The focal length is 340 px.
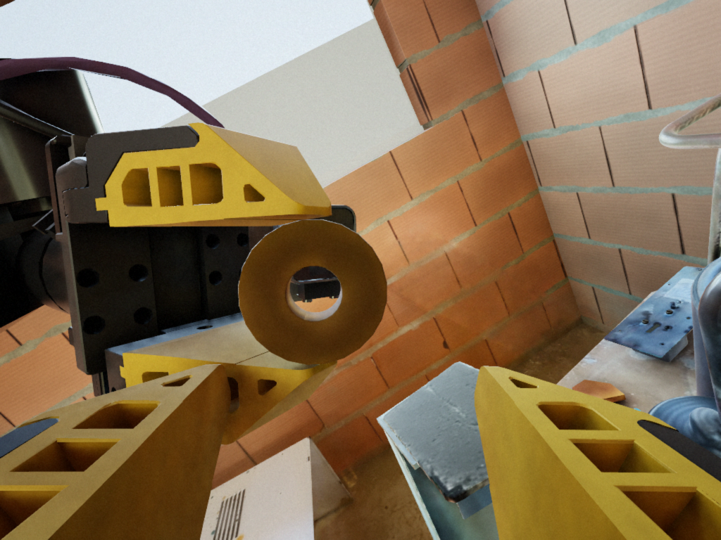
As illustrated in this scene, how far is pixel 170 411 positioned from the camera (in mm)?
66

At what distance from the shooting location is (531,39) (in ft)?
3.333

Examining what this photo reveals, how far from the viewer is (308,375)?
0.300 feet

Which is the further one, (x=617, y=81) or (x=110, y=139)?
(x=617, y=81)

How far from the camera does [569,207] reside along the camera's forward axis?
4.045ft

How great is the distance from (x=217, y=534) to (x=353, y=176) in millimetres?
1170

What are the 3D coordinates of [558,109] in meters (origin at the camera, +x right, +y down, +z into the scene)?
(0.611, -0.496, 1.057)

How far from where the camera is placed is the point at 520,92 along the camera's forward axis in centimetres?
115.7

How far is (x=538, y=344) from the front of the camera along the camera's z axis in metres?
1.493

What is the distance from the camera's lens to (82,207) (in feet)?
0.337

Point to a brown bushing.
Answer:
(269, 292)

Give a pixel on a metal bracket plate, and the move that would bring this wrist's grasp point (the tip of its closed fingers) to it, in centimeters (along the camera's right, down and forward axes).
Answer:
[668, 326], offset (40.5, 4.5, 35.3)

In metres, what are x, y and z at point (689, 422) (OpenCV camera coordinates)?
(0.160, 0.074, 0.166)

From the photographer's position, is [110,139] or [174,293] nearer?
[110,139]

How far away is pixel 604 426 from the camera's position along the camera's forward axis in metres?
0.065

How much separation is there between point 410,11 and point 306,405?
4.588ft

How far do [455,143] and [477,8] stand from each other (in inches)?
16.82

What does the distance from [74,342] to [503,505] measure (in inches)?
5.44

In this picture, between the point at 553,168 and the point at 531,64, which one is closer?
the point at 531,64
